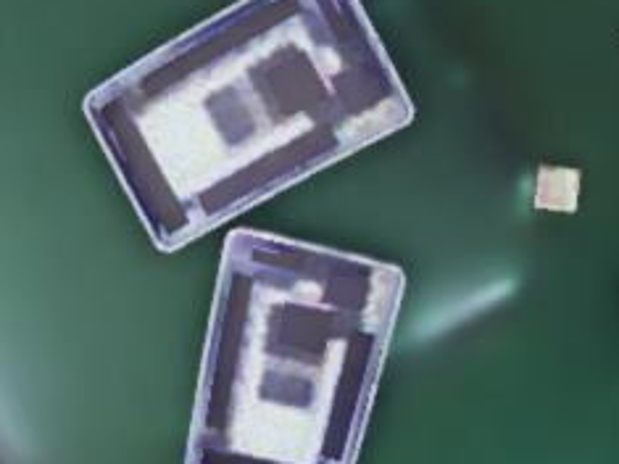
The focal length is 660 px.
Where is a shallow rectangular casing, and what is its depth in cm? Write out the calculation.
Pixel: (254, 394)
Edges: (203, 349), (376, 390)
Size in pixels = sqrt((376 - 203)^2 + (390 - 349)^2) = 178 px
Actual size: about 6.6 cm
Distance from the camera = focal length * actual size / size in pixels = 660 * 6.6 / 178 = 24.5 cm
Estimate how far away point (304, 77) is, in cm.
21.4
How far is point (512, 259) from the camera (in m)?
0.235
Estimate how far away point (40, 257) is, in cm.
23.3
